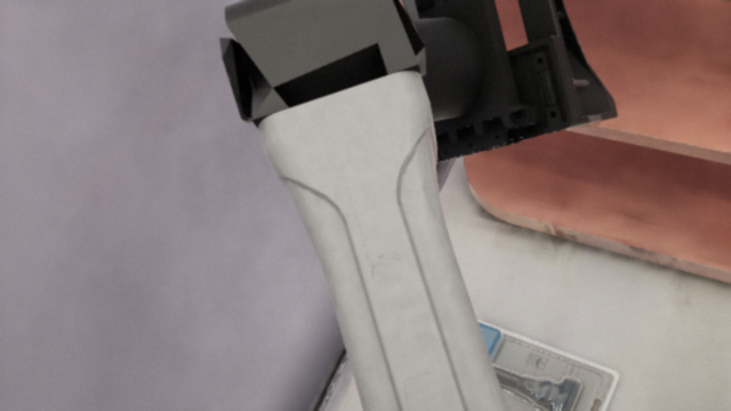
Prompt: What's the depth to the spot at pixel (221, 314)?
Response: approx. 27.1 in

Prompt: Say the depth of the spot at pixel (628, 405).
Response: approx. 29.7 in

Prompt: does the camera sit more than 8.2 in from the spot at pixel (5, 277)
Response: yes

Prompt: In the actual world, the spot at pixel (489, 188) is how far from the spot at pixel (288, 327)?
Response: approx. 10.8 in

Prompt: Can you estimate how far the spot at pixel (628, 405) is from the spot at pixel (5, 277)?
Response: approx. 21.6 in

